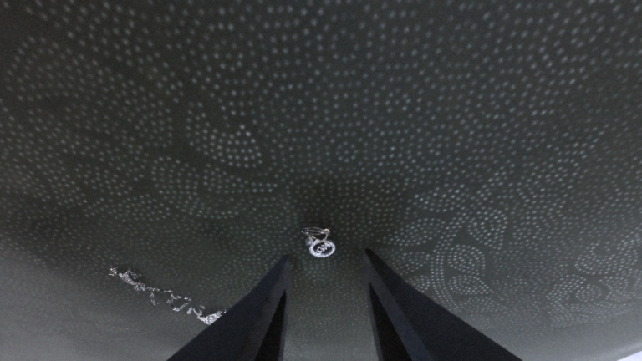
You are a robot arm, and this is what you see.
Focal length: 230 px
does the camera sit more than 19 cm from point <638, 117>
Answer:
no
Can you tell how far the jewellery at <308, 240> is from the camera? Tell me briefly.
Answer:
11.0 cm, roughly.
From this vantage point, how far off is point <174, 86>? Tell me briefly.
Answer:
Close to 7.3 cm.
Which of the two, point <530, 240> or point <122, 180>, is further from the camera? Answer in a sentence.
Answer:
My answer is point <530, 240>.
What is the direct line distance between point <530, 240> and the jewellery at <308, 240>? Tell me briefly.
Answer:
Best guess: 11.2 cm.
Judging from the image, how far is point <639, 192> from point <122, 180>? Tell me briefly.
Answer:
Straight line: 21.6 cm.
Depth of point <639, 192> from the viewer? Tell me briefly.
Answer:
Maybe 9.8 cm.
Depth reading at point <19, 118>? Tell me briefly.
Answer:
About 7.9 cm.
